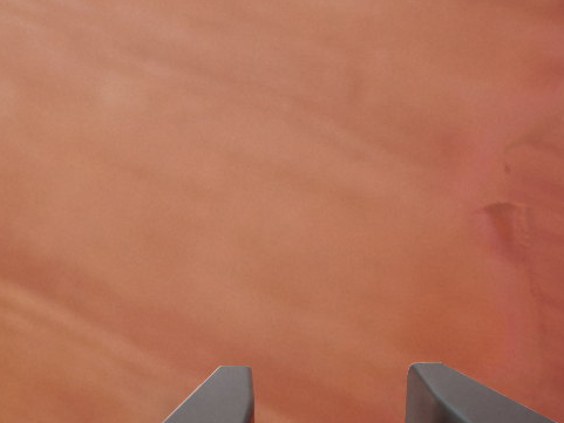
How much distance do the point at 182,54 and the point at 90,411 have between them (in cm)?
9.8

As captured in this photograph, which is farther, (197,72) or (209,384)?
(197,72)

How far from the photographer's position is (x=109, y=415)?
213 millimetres

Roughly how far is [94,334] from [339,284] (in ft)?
0.220

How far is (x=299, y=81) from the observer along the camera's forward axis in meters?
0.206

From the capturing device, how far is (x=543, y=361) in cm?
19.0

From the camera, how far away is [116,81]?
217 millimetres

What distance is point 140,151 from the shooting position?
0.704 ft

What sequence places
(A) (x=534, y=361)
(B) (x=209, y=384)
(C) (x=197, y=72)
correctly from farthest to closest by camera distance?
(C) (x=197, y=72) → (A) (x=534, y=361) → (B) (x=209, y=384)

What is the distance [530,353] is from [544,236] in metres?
0.027

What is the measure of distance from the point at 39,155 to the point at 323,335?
9.2 cm

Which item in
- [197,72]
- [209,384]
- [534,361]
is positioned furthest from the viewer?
[197,72]

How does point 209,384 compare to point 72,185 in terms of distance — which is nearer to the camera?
point 209,384

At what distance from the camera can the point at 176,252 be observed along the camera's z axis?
0.692ft

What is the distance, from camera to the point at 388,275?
19.9 centimetres

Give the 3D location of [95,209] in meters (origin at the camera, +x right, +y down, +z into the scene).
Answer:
(-0.050, -0.001, 0.216)

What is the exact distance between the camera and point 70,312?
217 millimetres

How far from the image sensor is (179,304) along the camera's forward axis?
0.210 m

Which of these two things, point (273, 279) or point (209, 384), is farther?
point (273, 279)

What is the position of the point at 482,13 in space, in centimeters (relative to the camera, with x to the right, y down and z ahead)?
(4.8, -4.8, 19.7)

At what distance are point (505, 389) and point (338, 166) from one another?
66mm

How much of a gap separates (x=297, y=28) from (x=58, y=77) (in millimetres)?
68

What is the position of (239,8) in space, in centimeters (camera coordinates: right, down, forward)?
(-1.1, -5.3, 21.0)
